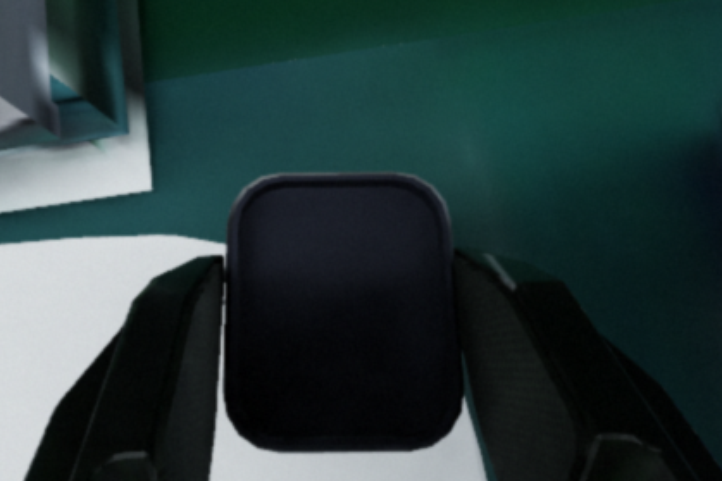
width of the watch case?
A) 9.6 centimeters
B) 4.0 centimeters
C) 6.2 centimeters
B
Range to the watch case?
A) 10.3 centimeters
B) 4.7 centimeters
A
